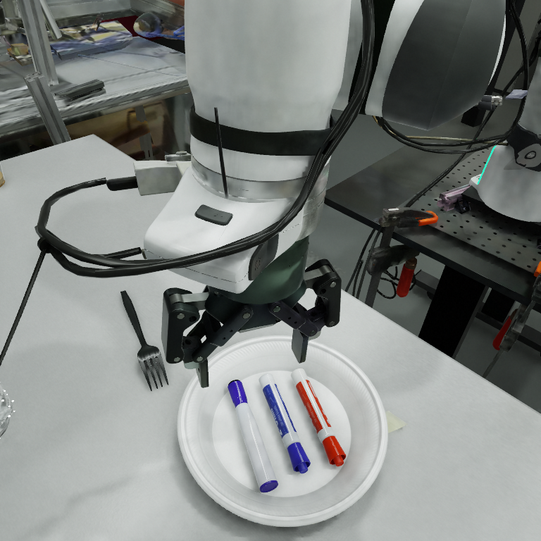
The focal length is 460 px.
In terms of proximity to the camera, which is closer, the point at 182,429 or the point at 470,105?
the point at 470,105

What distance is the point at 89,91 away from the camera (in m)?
1.175

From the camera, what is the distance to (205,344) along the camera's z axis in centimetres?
37.0

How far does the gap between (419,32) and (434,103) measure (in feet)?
0.136

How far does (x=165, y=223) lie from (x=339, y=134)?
110 mm

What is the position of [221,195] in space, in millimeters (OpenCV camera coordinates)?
(-28, -43, 268)

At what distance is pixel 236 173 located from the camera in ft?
0.841

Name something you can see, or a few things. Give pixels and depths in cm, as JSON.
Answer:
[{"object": "black fork", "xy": [145, 354], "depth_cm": 56.7}, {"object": "blue marker", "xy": [264, 380], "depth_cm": 54.0}, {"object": "red marker", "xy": [299, 374], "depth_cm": 54.8}, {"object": "white marker", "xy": [252, 433], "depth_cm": 48.6}]

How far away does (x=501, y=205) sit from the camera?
0.800 m

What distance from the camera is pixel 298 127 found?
0.246 m

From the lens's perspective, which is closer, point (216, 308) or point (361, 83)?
point (361, 83)

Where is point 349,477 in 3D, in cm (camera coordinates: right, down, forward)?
(7.8, 20.5, 45.8)

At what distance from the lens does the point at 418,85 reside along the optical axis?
0.277 metres

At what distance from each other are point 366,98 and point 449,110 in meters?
0.052

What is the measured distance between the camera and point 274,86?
0.737 feet

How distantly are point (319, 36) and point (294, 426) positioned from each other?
1.349 ft

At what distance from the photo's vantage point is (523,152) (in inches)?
29.44
